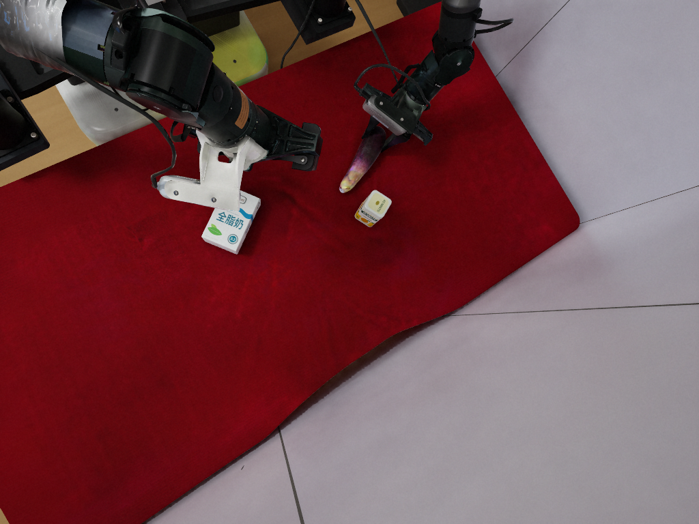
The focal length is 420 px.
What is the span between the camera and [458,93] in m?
0.955

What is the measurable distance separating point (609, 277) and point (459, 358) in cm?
23.1

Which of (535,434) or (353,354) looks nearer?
(535,434)

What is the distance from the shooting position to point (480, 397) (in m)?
0.457

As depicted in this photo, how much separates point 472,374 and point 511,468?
0.215 meters

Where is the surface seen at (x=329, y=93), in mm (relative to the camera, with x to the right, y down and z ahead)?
(-42, -351, 886)

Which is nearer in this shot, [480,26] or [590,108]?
[590,108]

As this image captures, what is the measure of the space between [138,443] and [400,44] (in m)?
0.944

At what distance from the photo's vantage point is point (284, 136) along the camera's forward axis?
0.473 meters

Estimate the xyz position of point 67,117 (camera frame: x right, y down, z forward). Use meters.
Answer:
(-0.978, -0.500, 1.472)

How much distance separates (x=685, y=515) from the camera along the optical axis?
21.0 centimetres

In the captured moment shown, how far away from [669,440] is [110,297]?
0.779 m

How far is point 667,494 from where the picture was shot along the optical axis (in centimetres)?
22.6

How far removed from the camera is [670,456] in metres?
0.248

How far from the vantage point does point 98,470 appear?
698 mm

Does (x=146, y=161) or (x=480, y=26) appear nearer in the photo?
(x=146, y=161)

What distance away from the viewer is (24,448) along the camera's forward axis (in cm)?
68.0
